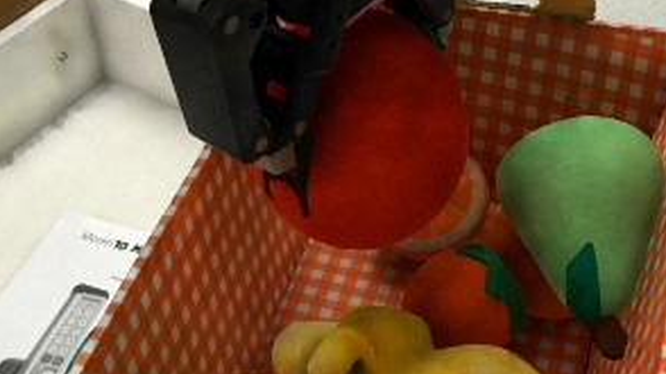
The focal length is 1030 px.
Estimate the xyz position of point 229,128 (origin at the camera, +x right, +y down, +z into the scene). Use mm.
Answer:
(-31, -18, 311)

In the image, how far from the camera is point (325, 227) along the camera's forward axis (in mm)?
369

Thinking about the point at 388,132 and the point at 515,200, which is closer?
the point at 388,132

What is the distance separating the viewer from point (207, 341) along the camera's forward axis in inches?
16.00

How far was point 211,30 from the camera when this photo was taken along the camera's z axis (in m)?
0.283

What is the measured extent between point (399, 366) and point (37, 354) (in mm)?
336

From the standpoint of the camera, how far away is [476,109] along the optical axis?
49.2 centimetres

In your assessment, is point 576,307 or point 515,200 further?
point 515,200

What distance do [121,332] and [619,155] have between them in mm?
195

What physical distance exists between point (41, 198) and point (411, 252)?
1.267 feet

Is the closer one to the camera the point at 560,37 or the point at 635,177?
the point at 635,177

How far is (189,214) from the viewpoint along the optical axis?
387 millimetres

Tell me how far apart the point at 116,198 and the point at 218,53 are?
0.486m

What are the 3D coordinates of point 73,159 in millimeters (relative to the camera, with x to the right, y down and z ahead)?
(-201, -21, 787)

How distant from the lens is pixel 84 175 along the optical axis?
0.774 metres

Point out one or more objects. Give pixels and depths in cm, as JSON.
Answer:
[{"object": "red plush toy", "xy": [408, 164], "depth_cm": 35.3}, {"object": "green pear plush toy", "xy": [567, 227], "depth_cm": 39.7}]

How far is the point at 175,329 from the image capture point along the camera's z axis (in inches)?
15.08

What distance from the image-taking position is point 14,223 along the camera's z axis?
2.425ft
